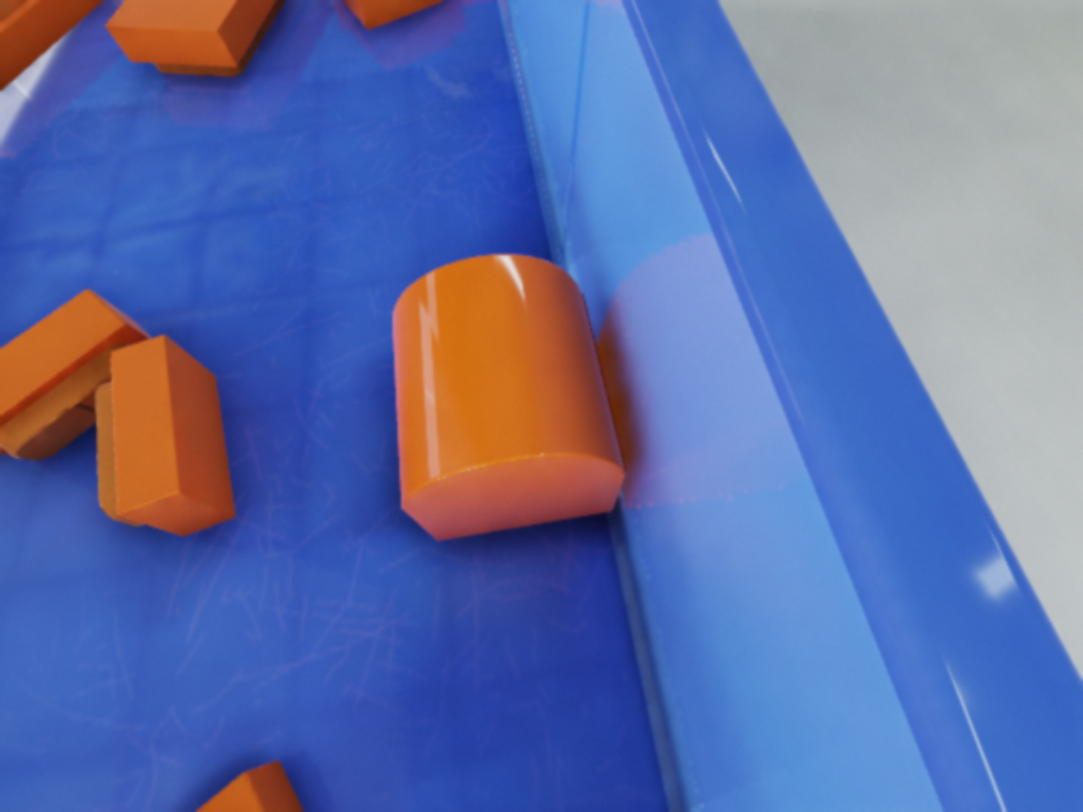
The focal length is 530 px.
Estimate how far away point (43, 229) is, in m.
0.128
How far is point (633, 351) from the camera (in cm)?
7.2
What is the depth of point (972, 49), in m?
0.148
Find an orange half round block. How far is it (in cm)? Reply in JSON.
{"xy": [461, 369], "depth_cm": 6.8}
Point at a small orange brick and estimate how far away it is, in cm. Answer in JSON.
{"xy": [158, 477], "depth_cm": 8.2}
